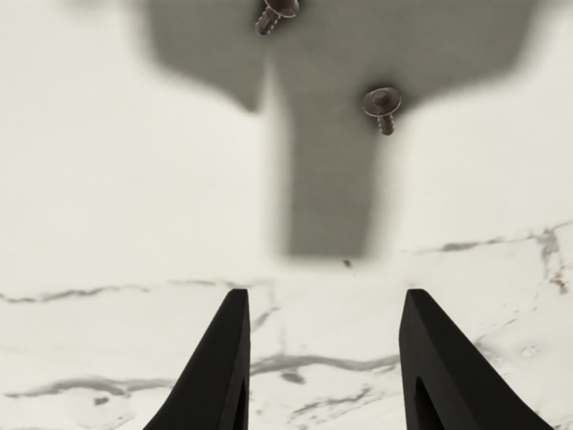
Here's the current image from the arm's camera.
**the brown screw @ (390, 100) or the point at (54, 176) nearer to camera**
The brown screw @ (390, 100).

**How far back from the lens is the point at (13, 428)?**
227 mm.

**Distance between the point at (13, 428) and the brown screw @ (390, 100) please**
197 mm.

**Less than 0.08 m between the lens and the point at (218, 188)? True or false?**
False.

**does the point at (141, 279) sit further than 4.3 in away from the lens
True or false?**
True.

